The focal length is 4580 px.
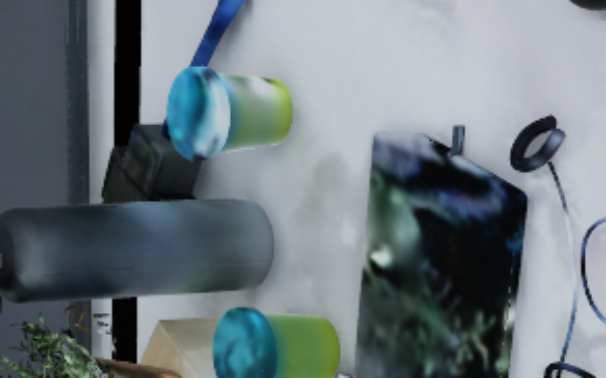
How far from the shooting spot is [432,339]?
3.355m

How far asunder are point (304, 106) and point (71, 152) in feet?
0.925

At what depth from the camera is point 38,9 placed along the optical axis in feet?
12.368

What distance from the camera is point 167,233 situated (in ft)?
11.380

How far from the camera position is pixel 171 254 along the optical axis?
3.468 m

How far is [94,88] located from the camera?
371.1 centimetres

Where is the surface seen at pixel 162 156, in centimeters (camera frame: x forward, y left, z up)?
(357.5, 10.9, 2.5)

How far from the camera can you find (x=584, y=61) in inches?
126.67

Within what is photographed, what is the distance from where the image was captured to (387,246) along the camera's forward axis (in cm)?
339.7

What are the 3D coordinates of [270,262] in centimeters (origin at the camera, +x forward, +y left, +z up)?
(352.7, 2.5, -5.7)

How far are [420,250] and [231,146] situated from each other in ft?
0.645

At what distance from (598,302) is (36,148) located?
2.357 feet

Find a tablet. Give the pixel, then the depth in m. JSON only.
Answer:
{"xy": [445, 293], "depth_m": 3.341}

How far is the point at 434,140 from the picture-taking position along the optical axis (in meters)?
3.353

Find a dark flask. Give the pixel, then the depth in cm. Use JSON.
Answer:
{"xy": [135, 258], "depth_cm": 345.0}
